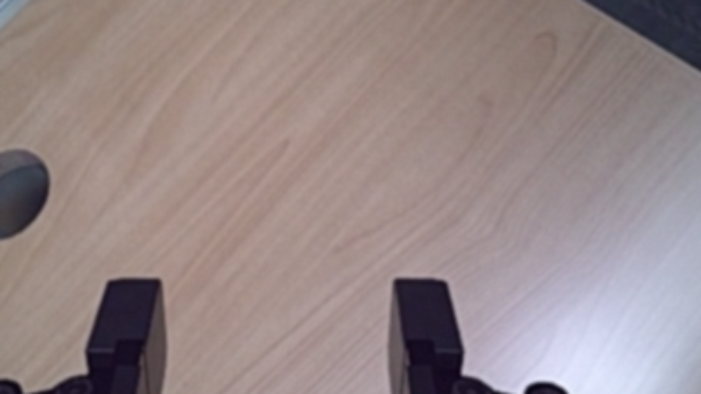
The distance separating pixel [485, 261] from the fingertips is 26.3 cm.
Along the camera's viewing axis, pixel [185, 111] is 47.6 cm out.
